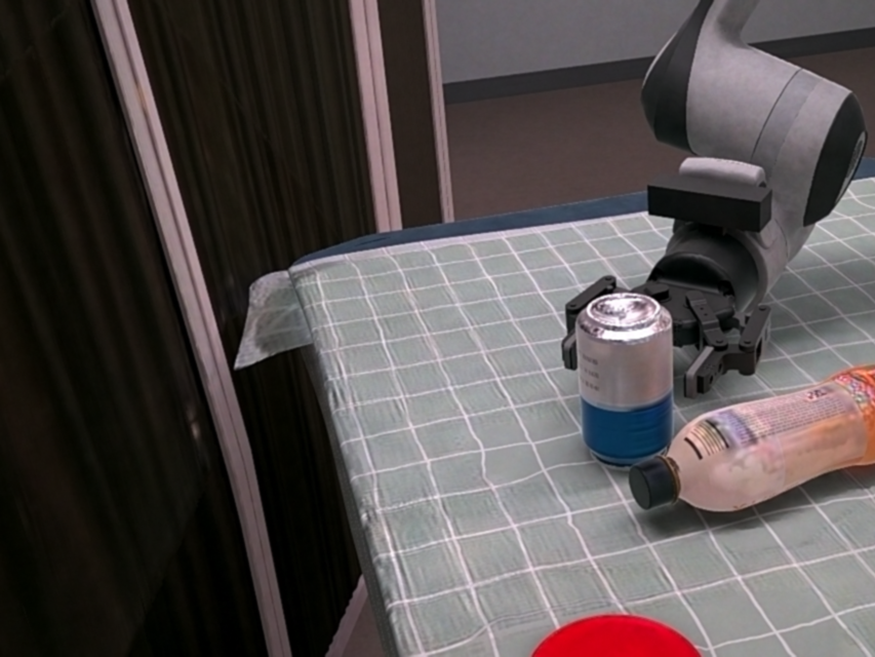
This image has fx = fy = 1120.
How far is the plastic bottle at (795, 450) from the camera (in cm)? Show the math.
Physical size ~ 5.8 cm
Edge pixels: (777, 396), (806, 481)
Size in the image = sqrt((806 - 777)**2 + (481 - 396)**2) = 90 px
Depth = focal length * physical size / size in the image = 1120 * 5.8 / 90 = 72.2 cm
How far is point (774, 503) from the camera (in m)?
0.73
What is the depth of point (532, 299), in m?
1.02
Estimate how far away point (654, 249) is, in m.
1.11
